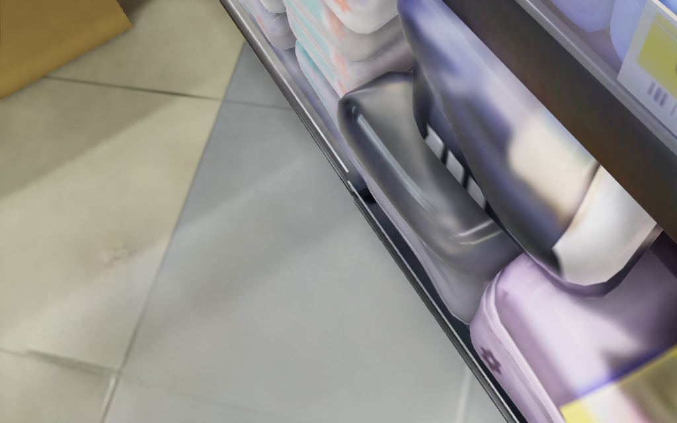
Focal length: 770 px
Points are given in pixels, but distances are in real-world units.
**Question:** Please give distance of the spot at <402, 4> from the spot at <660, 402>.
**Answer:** 22.5 cm

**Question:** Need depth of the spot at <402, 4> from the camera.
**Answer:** 38.5 cm

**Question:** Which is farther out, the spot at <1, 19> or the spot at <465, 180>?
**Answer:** the spot at <1, 19>

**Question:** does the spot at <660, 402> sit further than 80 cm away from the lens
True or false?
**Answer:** false

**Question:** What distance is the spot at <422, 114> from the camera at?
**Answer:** 43.4 cm

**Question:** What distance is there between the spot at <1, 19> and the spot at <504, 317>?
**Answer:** 62.4 cm

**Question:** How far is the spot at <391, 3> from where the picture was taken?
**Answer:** 41.4 cm

